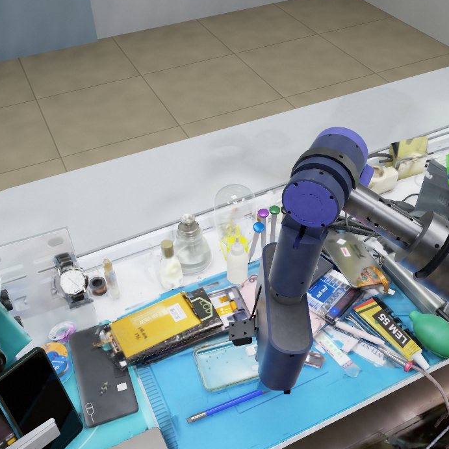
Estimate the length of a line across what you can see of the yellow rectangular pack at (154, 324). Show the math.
Physical span: about 15.3 cm
Opposite edges: (106, 352), (191, 303)
Span in the image = sqrt((191 - 106)^2 + (352 - 303)^2) = 98 px
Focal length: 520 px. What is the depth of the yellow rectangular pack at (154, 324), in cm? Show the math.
Distance = focal length * physical span / span in the image = 520 * 15.3 / 98 = 81.2 cm
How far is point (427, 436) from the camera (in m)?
1.443
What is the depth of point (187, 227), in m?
0.890
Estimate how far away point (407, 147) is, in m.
1.094
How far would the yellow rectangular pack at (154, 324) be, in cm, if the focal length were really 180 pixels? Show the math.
Distance = focal length * physical span / span in the image = 180 * 15.3 / 98 = 28.1 cm
